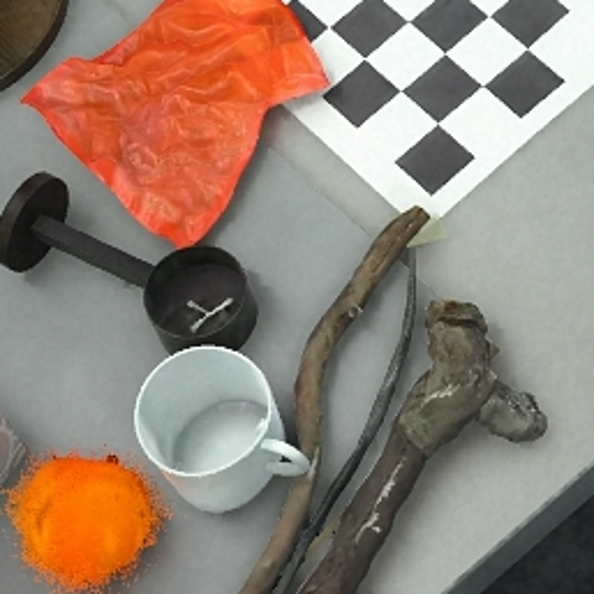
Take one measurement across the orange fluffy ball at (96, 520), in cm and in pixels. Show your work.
Real span: about 9.6 cm
Edges: (16, 515), (163, 525)
Span in the image = sqrt((163 - 16)^2 + (525 - 515)^2) = 147 px
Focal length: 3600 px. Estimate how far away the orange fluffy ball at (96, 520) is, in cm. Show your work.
Depth = focal length * real span / span in the image = 3600 * 9.6 / 147 = 235.1 cm
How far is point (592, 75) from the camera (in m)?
2.431
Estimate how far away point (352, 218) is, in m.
2.425
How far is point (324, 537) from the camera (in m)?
2.297
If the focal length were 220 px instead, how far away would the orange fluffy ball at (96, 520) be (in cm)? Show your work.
Depth = focal length * real span / span in the image = 220 * 9.6 / 147 = 14.4 cm
